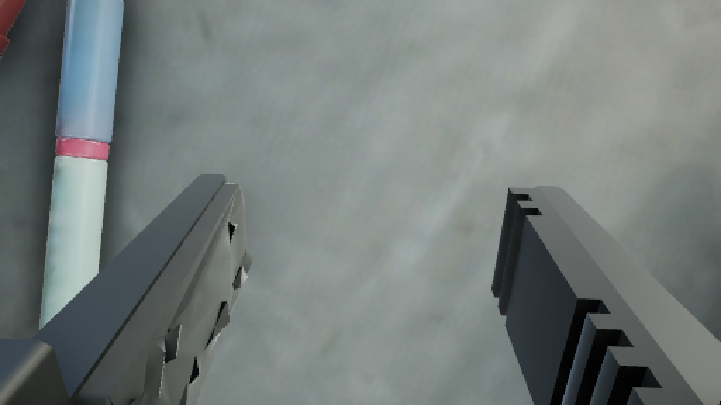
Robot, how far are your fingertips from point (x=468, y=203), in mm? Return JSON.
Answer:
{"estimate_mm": 91}
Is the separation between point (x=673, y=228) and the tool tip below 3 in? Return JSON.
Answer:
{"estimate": false}
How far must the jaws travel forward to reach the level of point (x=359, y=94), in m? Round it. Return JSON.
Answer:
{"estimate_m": 0.09}
